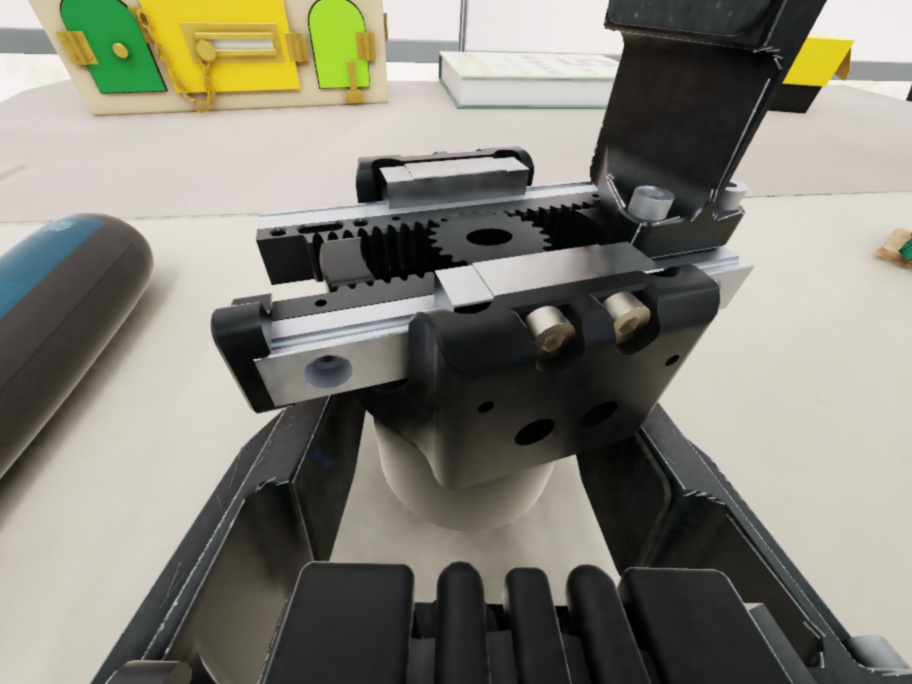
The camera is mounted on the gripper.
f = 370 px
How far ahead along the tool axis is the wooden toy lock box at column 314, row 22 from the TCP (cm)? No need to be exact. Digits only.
40
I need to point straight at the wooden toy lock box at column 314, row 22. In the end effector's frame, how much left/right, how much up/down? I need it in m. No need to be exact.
left: 0.14, up: 0.15
